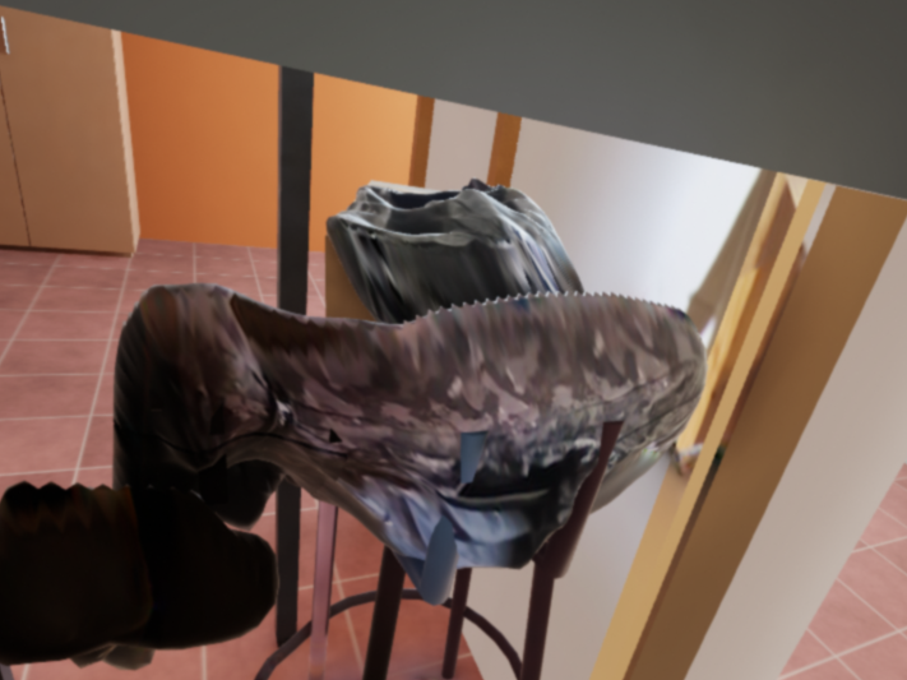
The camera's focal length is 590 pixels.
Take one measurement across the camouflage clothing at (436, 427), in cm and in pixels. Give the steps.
Actual size ≈ 49.9 cm
Edges: (113, 421), (682, 432)
Size in the image = √((682 − 113)² + (432 − 421)²) = 569 px
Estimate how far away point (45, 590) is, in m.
0.38
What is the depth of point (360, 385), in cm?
41.5
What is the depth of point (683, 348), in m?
0.54
